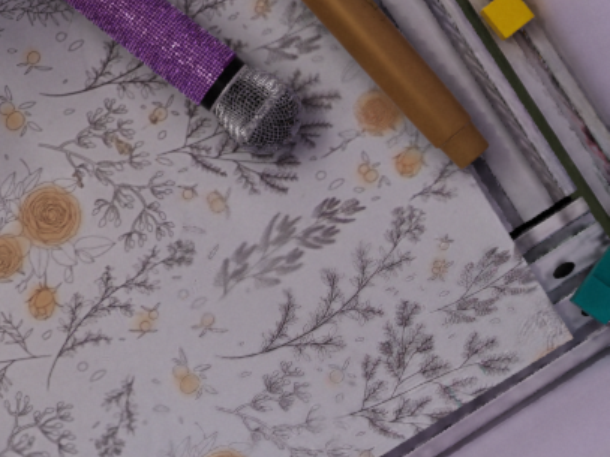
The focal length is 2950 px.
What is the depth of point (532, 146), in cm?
191.8
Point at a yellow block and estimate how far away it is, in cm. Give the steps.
Pixel: (505, 18)
Opposite edges: (491, 26), (522, 1)
Size in the image = sqrt((522 - 491)^2 + (26 - 1)^2) = 40 px
Real size: about 2.6 cm
Depth = focal length * real size / size in the image = 2950 * 2.6 / 40 = 191.8 cm
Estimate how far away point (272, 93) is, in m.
1.86
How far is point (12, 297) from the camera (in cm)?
189.8
